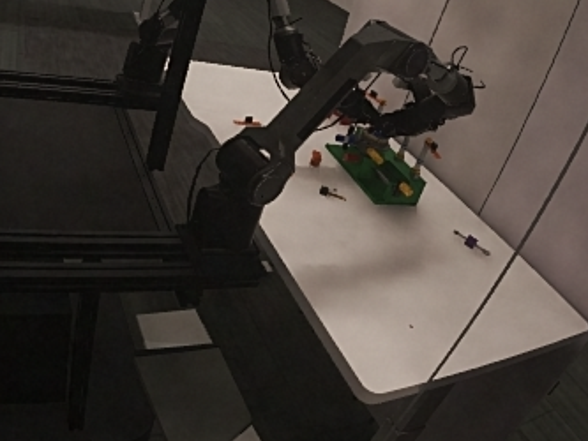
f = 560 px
Q: Which would the camera see as farther away: the point at (569, 279) or the point at (472, 177)? Reply in plain English.
A: That's the point at (472, 177).
Q: Distance to the point at (297, 196) exceeds distance to the point at (223, 253) by how much? Reply in plain English.
A: Close to 11.7 inches.
Q: Depth check: which is nearer the camera, the point at (532, 85) or the point at (311, 94)? Reply in plain English.
A: Going with the point at (311, 94).
Q: The point at (39, 403) — depth? Reply in plain English.
A: Depth: 41.2 inches.
